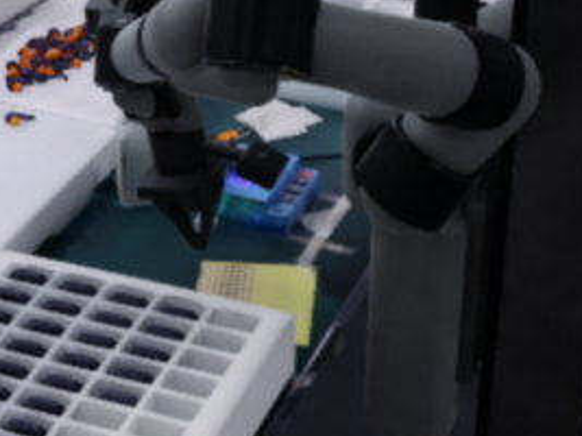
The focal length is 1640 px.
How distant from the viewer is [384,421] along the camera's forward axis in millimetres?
1726

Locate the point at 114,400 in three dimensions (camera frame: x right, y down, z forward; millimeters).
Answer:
(-159, 164, 1470)

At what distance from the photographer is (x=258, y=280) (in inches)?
68.22

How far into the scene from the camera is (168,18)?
4.262 ft

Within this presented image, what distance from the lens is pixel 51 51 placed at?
2065 millimetres

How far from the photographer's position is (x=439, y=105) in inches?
53.73

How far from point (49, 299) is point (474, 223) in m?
0.421

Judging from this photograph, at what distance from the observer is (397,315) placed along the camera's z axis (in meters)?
1.648

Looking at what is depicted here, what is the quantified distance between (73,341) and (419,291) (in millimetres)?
346

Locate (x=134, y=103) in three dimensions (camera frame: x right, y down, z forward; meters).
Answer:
(-0.147, -0.107, 1.527)

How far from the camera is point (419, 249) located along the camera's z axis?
1598 mm

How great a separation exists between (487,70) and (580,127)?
6.93 inches

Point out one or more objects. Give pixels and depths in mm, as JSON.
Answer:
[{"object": "white tray", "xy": [229, 376], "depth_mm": 1493}, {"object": "white foam board", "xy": [11, 182], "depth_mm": 1797}]

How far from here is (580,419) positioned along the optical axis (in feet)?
5.519

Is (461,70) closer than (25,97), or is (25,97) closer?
(461,70)

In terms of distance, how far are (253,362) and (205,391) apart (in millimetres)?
52
